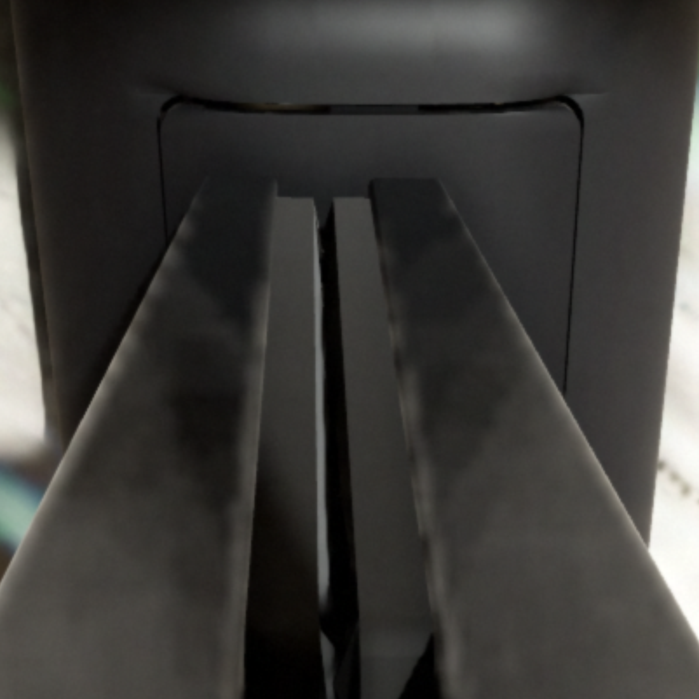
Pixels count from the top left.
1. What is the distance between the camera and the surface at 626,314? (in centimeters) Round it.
Maybe 9 cm.
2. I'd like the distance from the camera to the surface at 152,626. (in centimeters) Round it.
Approximately 3 cm.
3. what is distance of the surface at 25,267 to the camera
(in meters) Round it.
The camera is 0.10 m from the surface at 25,267.
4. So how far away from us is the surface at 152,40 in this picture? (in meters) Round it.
Looks like 0.08 m.
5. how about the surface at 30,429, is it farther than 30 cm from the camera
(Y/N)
N
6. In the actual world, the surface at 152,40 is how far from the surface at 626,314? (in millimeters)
They're about 35 mm apart.
